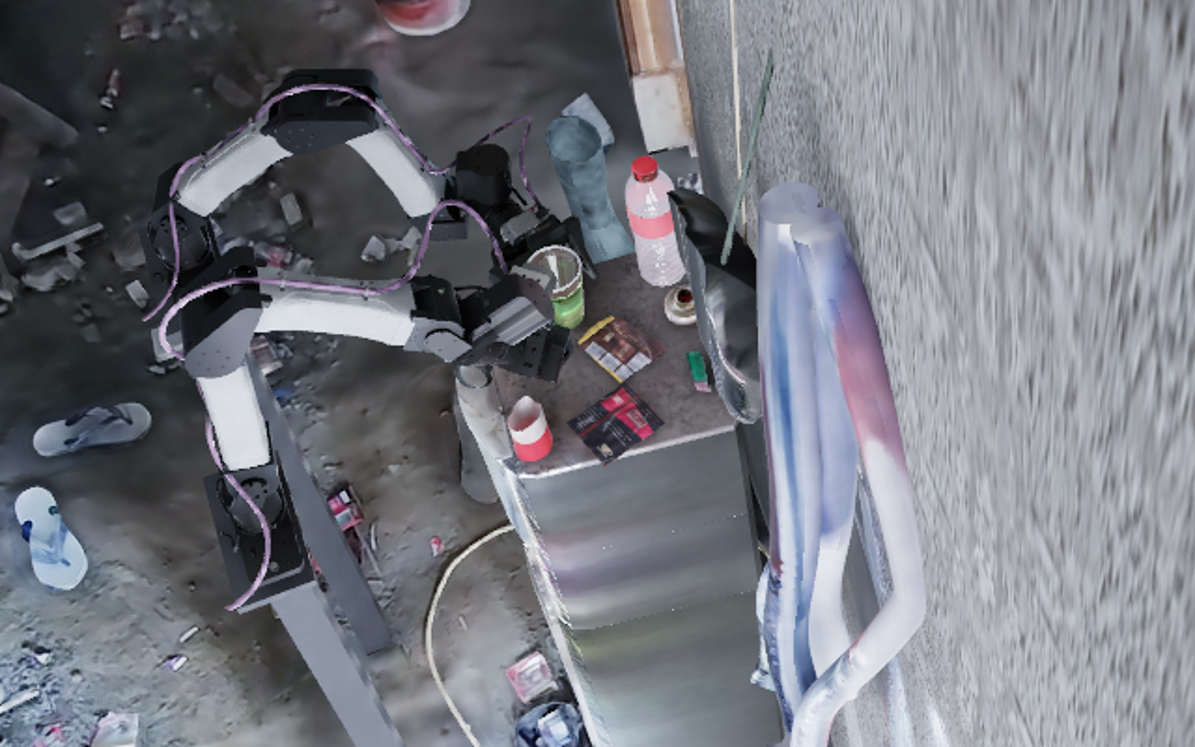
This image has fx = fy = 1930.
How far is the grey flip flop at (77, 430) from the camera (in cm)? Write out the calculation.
Physical size ≈ 25.1 cm
Opposite edges: (33, 435), (150, 422)
Size in pixels = sqrt((150 - 33)^2 + (435 - 422)^2) = 118 px
Depth = focal length * physical size / size in pixels = 1930 * 25.1 / 118 = 410.5 cm
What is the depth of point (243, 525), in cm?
233.7
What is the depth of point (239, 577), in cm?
240.7
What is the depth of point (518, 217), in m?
2.479
